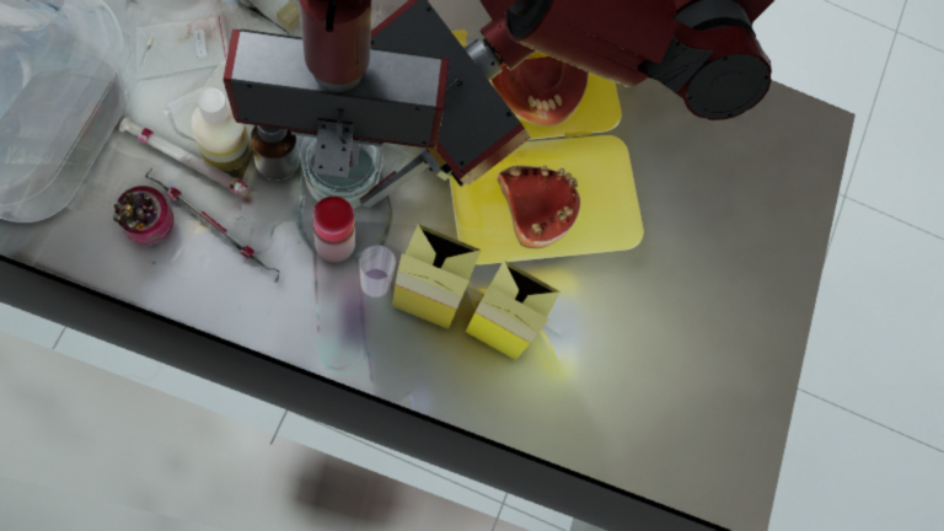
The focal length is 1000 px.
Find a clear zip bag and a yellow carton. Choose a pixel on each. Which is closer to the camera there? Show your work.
Clear zip bag: pixel (191, 37), depth ≈ 95.3 cm
Yellow carton: pixel (516, 311), depth ≈ 78.2 cm
Depths: 78.2 < 95.3
Closer to the camera: yellow carton
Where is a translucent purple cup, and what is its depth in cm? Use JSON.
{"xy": [380, 256], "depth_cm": 87.4}
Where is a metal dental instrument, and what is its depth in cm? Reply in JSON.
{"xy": [246, 248], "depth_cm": 89.3}
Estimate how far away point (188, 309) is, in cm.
88.2
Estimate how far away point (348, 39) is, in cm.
64.4
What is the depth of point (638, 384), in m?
0.912
